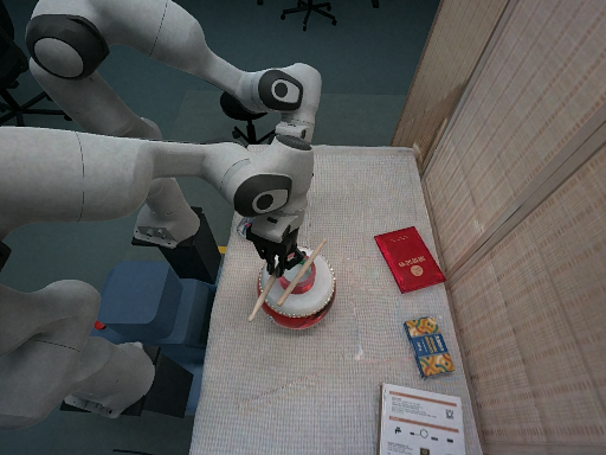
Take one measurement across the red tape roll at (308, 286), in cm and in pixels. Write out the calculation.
Real size: about 8.6 cm
Edges: (297, 294), (315, 269)
Apparent size = sqrt((315 - 297)^2 + (294 - 269)^2) = 31 px
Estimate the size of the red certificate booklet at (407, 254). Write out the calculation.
Real size: about 22.1 cm
Edges: (396, 231), (424, 287)
Apparent size = sqrt((424 - 396)^2 + (287 - 231)^2) = 63 px
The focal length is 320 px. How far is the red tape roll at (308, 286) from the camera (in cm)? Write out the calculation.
Distance = focal length * real size / apparent size = 320 * 8.6 / 31 = 88.8 cm
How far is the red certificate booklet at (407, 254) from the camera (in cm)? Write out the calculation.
Distance = focal length * real size / apparent size = 320 * 22.1 / 63 = 112.3 cm
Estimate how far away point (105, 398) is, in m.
0.747
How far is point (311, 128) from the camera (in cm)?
80.6
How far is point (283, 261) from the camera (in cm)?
73.2
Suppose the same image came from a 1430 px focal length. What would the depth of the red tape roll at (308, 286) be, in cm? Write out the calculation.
Distance = focal length * real size / apparent size = 1430 * 8.6 / 31 = 396.7 cm
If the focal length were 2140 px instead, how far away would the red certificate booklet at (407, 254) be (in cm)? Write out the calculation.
Distance = focal length * real size / apparent size = 2140 * 22.1 / 63 = 750.7 cm
